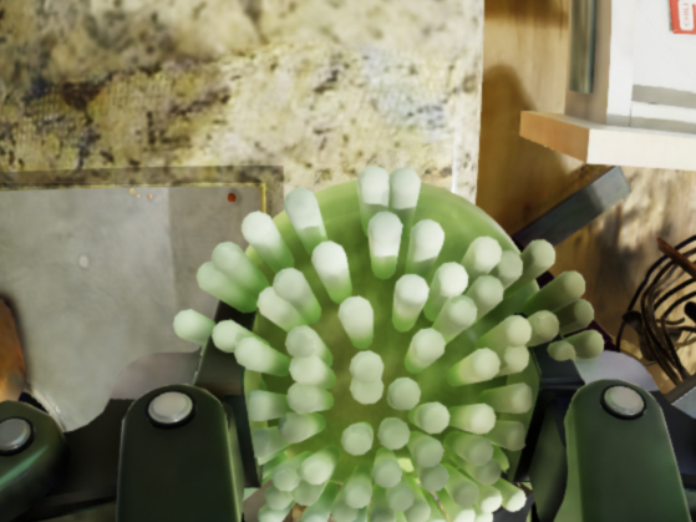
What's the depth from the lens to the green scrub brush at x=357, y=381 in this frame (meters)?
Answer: Approximately 0.066m.
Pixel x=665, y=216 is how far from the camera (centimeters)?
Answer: It's about 112.9cm away.
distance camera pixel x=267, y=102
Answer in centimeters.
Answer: Estimated at 22.1cm.
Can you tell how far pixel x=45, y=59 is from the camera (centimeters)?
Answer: Somewhere near 21.0cm.
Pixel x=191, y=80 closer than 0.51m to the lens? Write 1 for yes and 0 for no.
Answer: 1
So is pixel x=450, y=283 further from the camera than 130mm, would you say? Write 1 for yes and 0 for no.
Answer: 0
